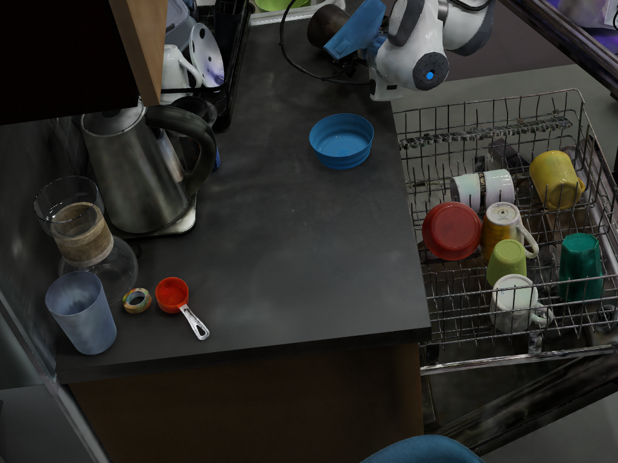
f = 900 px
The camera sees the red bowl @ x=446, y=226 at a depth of 1.76 m.
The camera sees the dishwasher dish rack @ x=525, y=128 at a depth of 1.89 m.
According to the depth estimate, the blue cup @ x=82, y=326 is 1.39 m from the camera.
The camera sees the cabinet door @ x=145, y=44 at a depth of 1.01 m.
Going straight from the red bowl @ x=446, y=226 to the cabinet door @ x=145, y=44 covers 0.90 m.
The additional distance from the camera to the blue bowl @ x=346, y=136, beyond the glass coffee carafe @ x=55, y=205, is 0.28 m.
